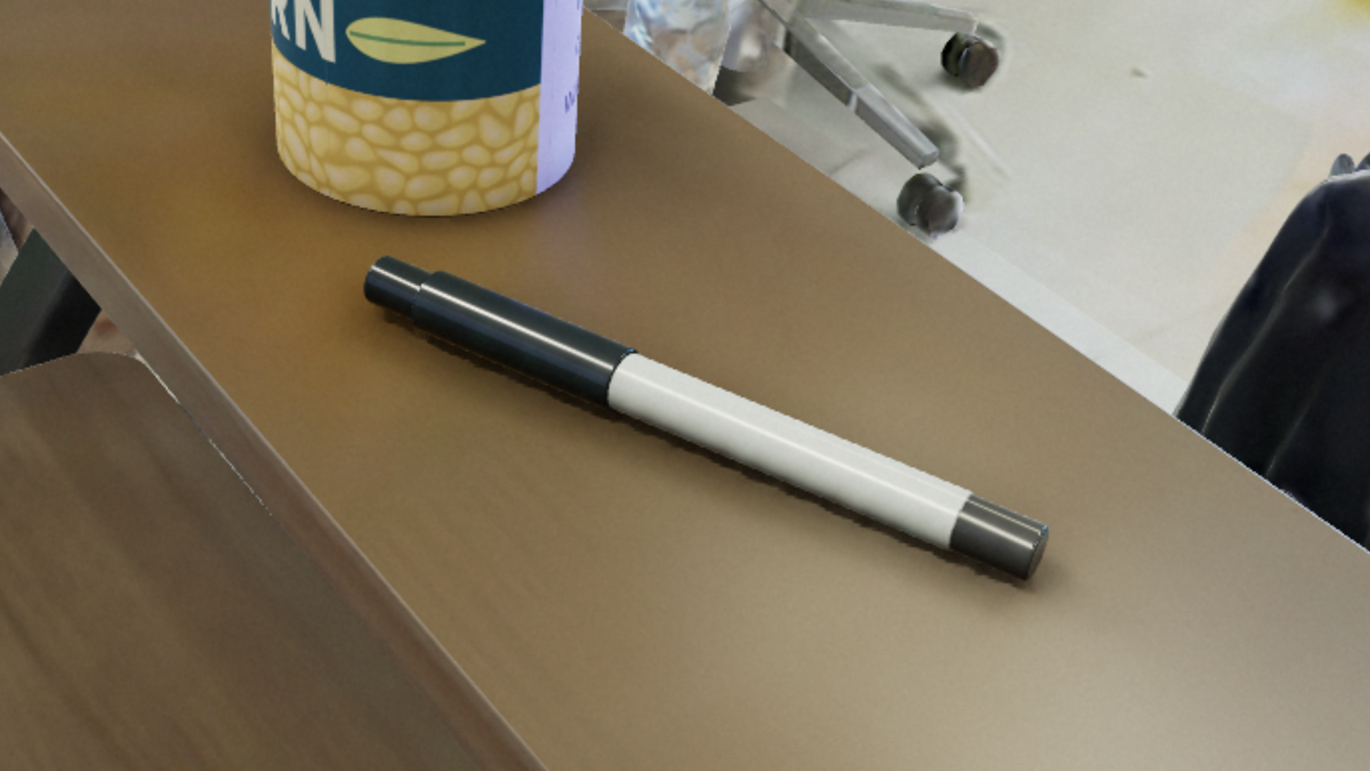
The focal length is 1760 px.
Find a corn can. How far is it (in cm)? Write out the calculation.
Location: (382, 16)
Edges: (271, 30), (581, 30)
Span in the image = 581 - 271 = 310 px
Actual span ~ 6.1 cm
Depth = focal length * actual span / span in the image = 1760 * 6.1 / 310 = 34.6 cm
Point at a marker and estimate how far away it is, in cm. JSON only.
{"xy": [703, 412], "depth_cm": 30.3}
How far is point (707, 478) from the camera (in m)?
0.304
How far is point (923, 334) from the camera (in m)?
0.351
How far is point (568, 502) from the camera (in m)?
0.294
